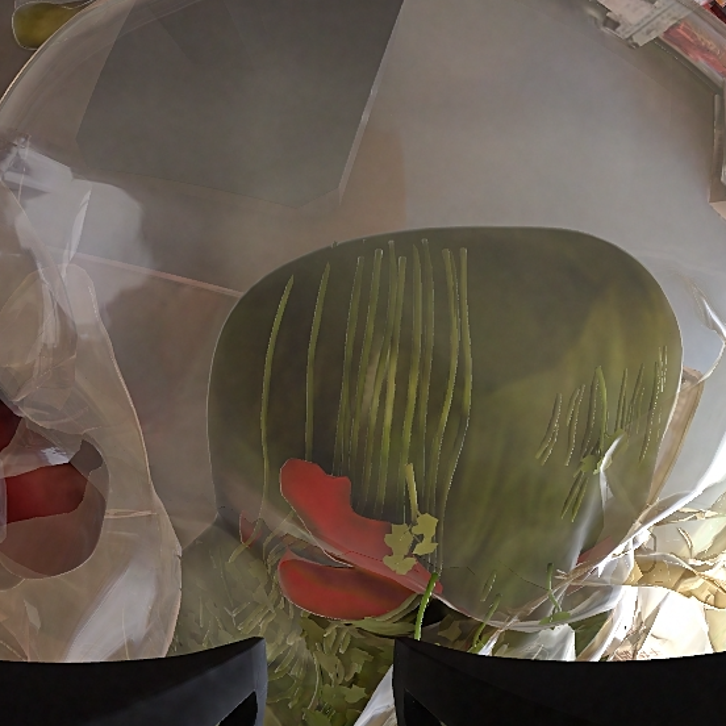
distance from camera to the spot at column 620, row 668, in meters? Round it.
0.03 meters

Roughly how far is the spot at column 36, row 500 from the spot at column 379, row 614 in the actual scene, in meters? Round it.
0.16 meters

What depth would a depth sensor at the camera report for the spot at column 379, row 614, in meters? Round it.
0.14 meters

Quick one: the spot at column 384, row 653 or the spot at column 228, row 677, which is farther out from the camera?
The spot at column 384, row 653

Please compute the straight-line distance between the spot at column 337, row 650 and the spot at column 620, row 668. In meters, please. Round it.
0.16 meters

i need the depth for the spot at column 337, row 650
In meters, please. Round it.
0.15 meters

What distance separates the spot at column 36, row 500 from the camera, in meters? Round it.
0.14 meters

